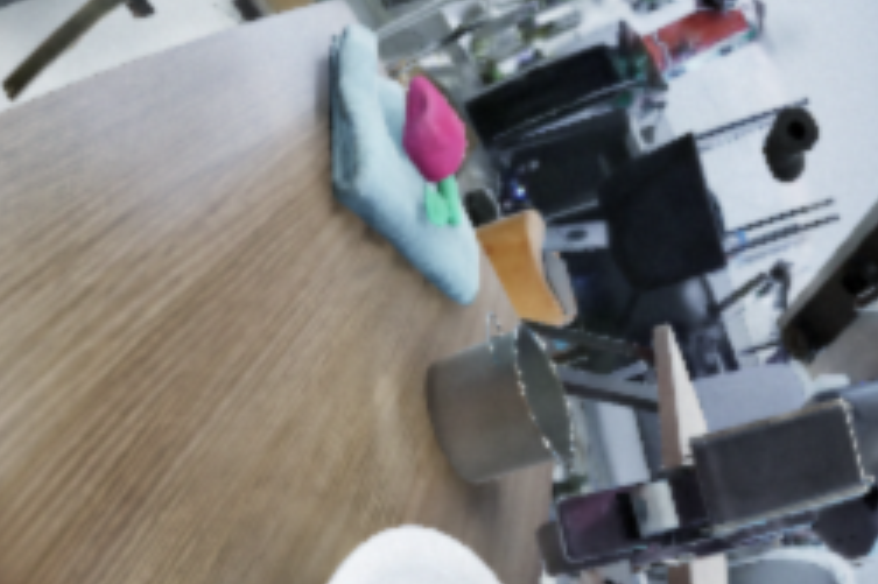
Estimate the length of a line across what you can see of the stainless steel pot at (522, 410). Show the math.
True size ≈ 10.6 cm
Edge pixels: (487, 315), (506, 474)
Size in pixels = √((506 − 487)² + (474 − 315)²) = 160 px
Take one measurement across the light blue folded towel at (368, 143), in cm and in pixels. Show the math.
True size ≈ 18.3 cm
Edge pixels: (328, 63), (442, 289)
Size in pixels = √((442 − 328)² + (289 − 63)²) = 253 px
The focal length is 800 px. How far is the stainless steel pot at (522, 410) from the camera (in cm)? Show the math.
Distance from the camera = focal length × true size ÷ size in pixels = 800 × 10.6 ÷ 160 = 53.0 cm
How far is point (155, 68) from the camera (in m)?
0.353
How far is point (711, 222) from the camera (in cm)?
177.7
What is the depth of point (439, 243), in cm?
55.8
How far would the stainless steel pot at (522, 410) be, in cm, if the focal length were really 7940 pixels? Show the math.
Distance from the camera = focal length × true size ÷ size in pixels = 7940 × 10.6 ÷ 160 = 526.0 cm
